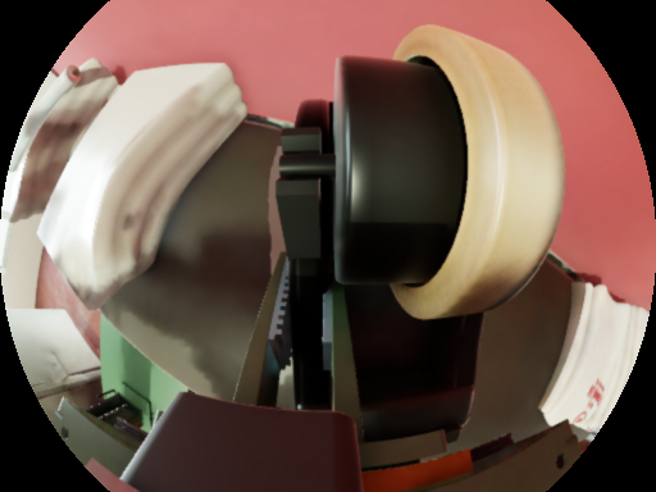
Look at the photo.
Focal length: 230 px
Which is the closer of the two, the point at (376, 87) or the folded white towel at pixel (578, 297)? the point at (376, 87)
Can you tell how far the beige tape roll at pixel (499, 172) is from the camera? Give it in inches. 1.0 inches
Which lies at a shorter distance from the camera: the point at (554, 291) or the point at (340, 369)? the point at (340, 369)
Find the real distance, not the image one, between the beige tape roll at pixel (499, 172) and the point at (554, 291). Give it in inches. 19.5 inches
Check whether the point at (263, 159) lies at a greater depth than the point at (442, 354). yep
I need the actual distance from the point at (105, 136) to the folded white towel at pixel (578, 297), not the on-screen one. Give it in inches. 35.8 inches
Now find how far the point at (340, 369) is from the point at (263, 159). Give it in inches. 12.4 inches
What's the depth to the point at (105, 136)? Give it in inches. 7.6 inches
